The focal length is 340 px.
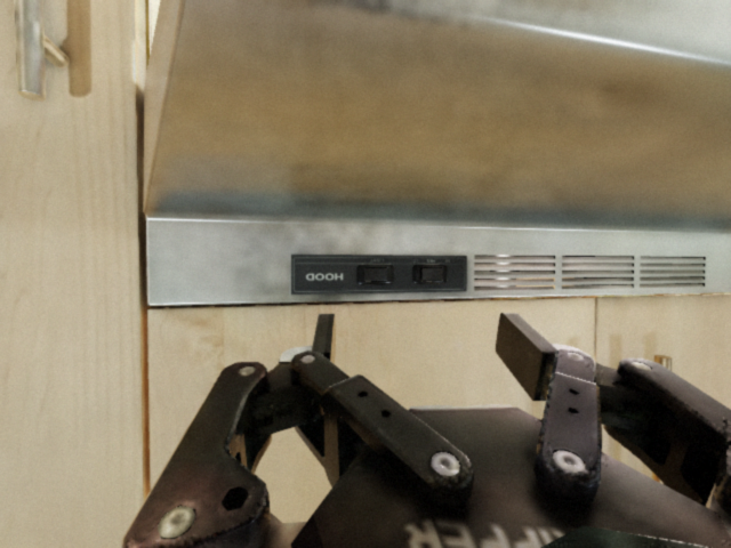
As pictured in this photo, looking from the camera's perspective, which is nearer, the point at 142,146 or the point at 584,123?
the point at 584,123

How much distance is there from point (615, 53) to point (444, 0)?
0.08m

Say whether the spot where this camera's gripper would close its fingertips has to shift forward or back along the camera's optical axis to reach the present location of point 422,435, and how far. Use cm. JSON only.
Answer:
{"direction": "back", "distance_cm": 9.5}

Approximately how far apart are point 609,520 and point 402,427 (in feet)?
0.14

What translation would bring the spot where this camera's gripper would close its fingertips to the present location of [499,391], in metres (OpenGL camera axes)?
(0.095, -0.079, -0.131)

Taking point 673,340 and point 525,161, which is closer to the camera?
point 525,161

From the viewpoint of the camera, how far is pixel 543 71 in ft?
0.51

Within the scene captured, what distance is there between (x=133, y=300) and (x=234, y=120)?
0.15 m

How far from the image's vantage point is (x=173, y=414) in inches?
9.55

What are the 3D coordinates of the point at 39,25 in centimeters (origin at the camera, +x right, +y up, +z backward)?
(-18.8, 14.4, -19.5)

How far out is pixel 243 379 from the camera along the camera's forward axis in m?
0.10

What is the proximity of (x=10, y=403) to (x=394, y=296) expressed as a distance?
0.27 metres

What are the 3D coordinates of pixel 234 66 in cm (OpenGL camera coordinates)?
(-5.4, 8.6, -14.0)

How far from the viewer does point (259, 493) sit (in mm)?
65

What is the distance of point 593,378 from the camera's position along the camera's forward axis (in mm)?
103

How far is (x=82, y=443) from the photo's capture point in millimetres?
230

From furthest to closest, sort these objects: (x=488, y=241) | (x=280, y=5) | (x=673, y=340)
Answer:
(x=673, y=340), (x=488, y=241), (x=280, y=5)

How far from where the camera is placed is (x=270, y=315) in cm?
25.5

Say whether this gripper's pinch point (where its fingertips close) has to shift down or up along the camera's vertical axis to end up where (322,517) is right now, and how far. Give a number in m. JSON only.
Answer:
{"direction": "down", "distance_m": 0.021}

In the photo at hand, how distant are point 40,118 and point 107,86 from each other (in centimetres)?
4.6

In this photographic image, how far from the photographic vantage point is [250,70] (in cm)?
14.2

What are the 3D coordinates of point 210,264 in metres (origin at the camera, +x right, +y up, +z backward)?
(-0.111, 0.007, -0.242)

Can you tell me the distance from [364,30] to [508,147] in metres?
0.11

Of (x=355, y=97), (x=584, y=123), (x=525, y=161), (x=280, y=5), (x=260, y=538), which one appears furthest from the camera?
(x=525, y=161)

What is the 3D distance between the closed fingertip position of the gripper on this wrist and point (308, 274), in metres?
0.11

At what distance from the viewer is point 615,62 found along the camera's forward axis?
0.15 metres
